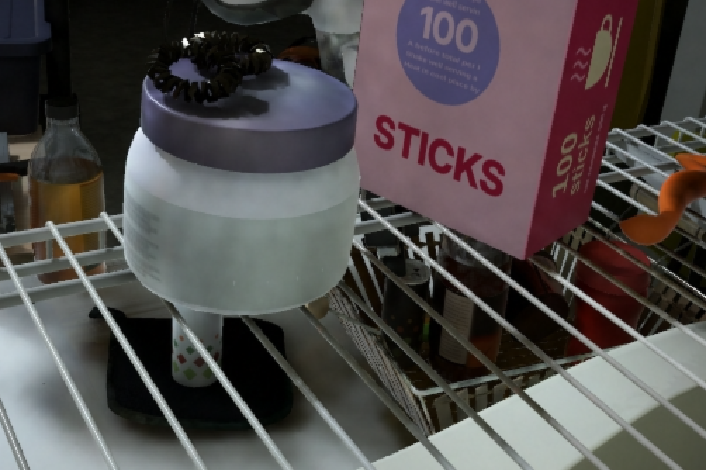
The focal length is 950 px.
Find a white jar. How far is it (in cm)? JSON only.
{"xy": [210, 238], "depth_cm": 37.0}
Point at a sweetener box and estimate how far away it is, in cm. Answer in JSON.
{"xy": [501, 109], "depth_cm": 45.0}
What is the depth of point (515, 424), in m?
0.644
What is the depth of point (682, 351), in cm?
68.3
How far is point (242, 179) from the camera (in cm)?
36.6
